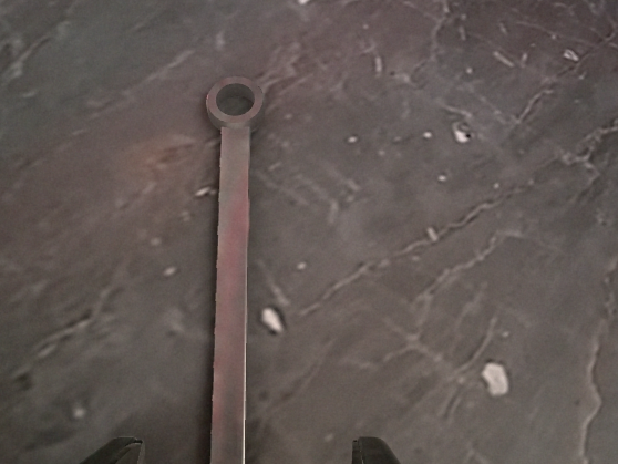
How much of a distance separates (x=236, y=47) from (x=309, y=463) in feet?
0.414

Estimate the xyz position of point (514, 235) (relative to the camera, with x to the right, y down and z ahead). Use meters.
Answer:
(0.057, 0.001, 0.170)

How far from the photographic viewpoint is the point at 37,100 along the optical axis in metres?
0.185

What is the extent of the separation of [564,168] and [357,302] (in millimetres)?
74

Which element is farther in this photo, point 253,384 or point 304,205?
point 304,205

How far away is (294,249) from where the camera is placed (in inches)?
6.59

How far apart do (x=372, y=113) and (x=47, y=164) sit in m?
0.097

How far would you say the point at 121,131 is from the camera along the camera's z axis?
18.1 centimetres

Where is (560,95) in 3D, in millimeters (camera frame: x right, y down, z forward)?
(77, -42, 189)

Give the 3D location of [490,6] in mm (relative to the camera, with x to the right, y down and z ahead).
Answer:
(59, -73, 202)

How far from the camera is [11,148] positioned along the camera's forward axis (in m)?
0.178

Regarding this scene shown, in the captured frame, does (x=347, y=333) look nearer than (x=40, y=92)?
Yes

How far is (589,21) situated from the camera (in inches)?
7.87

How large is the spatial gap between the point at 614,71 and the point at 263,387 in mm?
145

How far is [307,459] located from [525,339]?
0.212ft

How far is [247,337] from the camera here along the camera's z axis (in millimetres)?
153

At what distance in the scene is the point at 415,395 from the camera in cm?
15.2

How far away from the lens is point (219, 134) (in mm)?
181

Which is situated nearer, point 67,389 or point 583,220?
point 67,389

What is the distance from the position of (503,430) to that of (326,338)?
0.163 feet

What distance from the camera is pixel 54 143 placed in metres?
0.179
